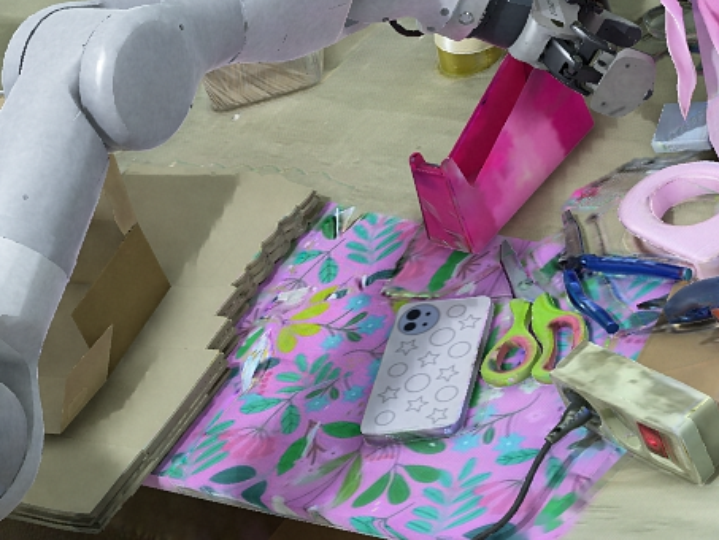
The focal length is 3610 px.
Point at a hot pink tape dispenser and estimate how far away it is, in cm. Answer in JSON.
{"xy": [527, 150], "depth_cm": 294.2}
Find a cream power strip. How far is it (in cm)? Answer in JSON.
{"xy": [653, 405], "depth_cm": 260.3}
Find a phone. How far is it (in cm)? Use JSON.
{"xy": [440, 343], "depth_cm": 282.2}
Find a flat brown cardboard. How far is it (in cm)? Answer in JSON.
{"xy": [216, 207], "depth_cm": 305.5}
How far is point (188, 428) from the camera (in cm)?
286.8
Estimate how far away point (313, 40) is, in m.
2.737
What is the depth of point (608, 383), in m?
2.642
